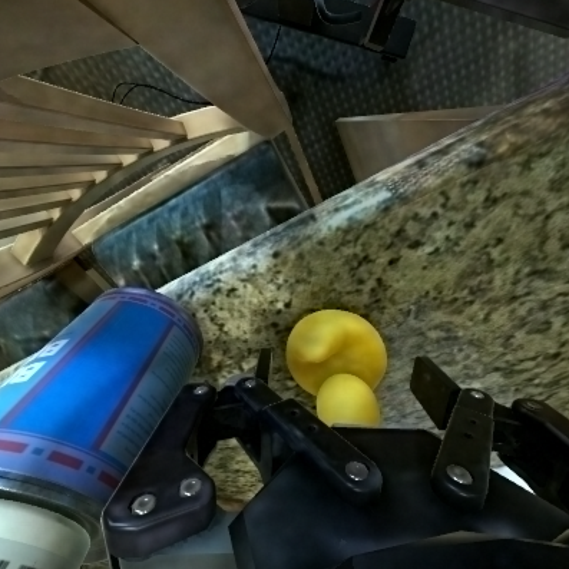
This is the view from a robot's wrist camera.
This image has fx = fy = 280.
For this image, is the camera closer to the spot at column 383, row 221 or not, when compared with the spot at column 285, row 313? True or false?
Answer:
true
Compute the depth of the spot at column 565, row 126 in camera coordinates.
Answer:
approximately 13.0 centimetres
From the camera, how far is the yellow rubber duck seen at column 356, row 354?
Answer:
approximately 15.8 centimetres
